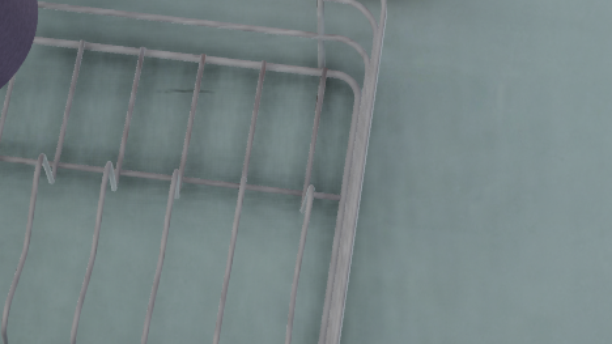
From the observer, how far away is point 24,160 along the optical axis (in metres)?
0.795

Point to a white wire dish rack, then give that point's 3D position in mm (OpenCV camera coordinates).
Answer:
(353, 182), at (21, 5, 711)

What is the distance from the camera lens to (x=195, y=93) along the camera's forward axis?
799 mm

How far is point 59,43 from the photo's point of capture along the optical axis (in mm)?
816

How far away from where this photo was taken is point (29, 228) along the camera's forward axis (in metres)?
0.731

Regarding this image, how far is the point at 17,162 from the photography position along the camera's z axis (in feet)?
2.613

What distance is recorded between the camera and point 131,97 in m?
0.801

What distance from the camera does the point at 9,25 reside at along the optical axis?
641 mm

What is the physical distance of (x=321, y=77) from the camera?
0.799m
